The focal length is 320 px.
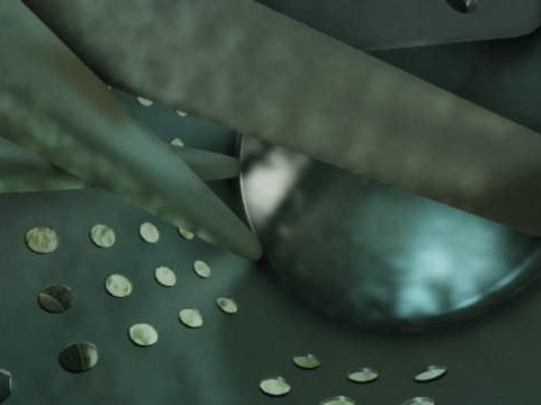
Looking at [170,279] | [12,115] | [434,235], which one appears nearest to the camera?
[12,115]

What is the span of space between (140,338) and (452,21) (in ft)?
0.647

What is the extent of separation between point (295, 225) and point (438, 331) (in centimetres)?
5.7

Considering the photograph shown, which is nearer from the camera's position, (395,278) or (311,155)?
(311,155)

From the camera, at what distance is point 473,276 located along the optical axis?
9.1cm

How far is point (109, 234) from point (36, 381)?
6.15 inches

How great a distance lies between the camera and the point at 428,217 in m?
0.098

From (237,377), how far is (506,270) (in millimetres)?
75

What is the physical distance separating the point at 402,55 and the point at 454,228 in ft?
0.183

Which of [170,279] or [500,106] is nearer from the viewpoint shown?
[500,106]

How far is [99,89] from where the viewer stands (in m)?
0.033

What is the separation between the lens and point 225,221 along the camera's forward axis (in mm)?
76

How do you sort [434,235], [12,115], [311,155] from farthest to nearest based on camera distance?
[434,235] > [311,155] > [12,115]

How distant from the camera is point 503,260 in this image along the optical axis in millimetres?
87

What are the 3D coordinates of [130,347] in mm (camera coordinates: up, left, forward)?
(-34, 33, 75)

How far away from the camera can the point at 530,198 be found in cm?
6.9

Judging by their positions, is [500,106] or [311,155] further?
[500,106]

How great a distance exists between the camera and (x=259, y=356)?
0.286ft

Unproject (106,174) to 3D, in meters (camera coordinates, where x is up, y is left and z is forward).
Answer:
(0.003, 0.018, 0.036)

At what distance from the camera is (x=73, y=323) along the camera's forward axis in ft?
0.238

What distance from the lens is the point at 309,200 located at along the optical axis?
0.396ft

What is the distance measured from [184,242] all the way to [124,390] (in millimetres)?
54

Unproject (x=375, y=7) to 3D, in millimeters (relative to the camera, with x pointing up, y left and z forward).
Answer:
(37, -20, 61)
